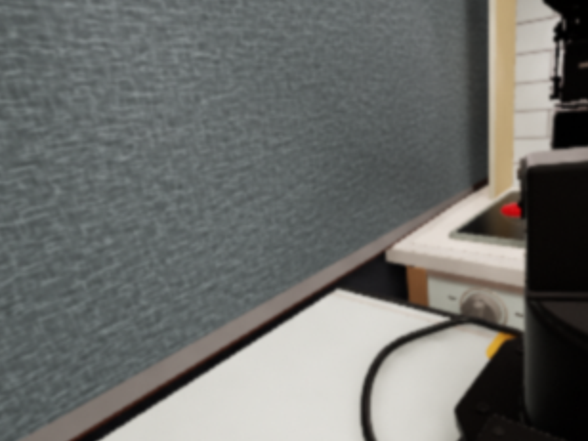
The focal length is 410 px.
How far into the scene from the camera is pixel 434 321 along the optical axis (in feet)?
0.930

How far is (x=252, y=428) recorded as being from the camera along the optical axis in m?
0.223

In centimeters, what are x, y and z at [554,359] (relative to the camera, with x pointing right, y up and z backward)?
(8.6, -4.6, -11.8)

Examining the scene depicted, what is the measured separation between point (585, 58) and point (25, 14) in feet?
1.181

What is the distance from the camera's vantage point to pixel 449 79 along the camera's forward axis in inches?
20.33

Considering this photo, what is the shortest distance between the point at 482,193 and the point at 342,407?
465mm

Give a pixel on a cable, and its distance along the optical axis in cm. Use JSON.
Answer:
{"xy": [504, 329], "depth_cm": 24.5}

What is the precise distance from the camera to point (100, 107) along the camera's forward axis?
258mm

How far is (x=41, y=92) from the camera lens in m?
0.241

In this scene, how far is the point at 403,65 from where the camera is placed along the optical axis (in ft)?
1.464

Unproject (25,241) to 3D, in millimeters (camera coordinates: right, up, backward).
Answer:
(-133, -13, -240)

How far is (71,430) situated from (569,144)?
40.3cm

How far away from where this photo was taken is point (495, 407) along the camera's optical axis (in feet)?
0.541

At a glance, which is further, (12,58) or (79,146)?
(79,146)

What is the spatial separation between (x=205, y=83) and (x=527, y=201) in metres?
0.234

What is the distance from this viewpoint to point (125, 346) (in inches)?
10.83

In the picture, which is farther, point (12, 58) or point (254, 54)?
point (254, 54)

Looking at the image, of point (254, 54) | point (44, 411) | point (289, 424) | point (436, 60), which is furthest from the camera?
point (436, 60)
